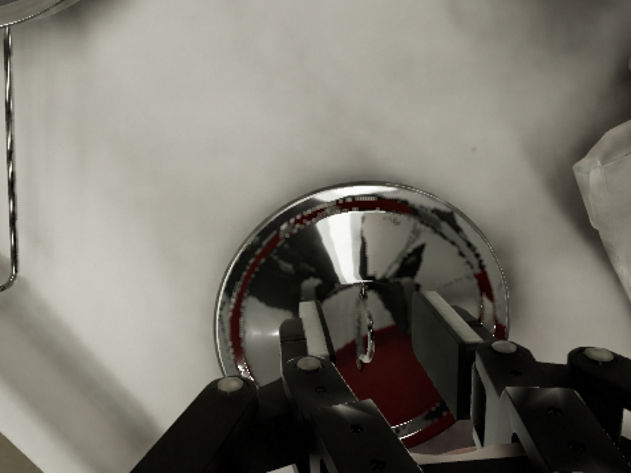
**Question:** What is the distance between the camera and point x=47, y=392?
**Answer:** 15.6 centimeters

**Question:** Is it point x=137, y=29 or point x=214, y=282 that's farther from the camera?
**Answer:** point x=214, y=282

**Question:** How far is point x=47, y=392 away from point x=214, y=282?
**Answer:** 6.1 centimeters

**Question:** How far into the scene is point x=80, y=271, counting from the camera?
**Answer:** 16.4 centimeters

